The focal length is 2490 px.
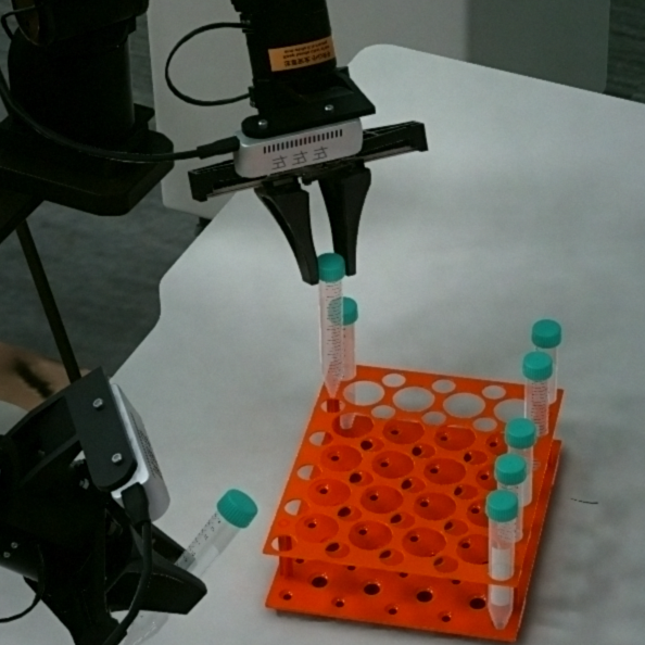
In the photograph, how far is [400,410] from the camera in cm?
175.1

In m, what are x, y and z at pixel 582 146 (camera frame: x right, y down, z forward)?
(0.222, -0.150, 2.115)

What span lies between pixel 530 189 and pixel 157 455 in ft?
1.45

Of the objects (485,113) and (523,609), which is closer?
(523,609)

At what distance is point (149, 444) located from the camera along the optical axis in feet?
4.20

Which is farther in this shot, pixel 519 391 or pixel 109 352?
pixel 109 352

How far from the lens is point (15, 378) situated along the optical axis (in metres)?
3.09

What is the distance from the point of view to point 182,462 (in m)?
1.80

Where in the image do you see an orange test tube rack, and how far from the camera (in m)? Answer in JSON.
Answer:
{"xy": [404, 551], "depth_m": 1.636}

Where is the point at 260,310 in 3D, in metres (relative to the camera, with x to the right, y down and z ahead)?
(-0.049, -0.010, 1.945)

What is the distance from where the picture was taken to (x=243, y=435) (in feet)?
5.98

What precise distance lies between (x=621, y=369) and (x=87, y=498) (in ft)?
2.19

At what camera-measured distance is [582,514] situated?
174.5cm

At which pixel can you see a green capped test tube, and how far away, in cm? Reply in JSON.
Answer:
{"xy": [334, 312], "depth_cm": 170.2}

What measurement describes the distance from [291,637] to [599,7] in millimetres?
1796

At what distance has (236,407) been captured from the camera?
72.84 inches

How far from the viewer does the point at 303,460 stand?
171.1cm

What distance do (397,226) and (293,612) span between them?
45.5cm

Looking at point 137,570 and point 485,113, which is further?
point 485,113
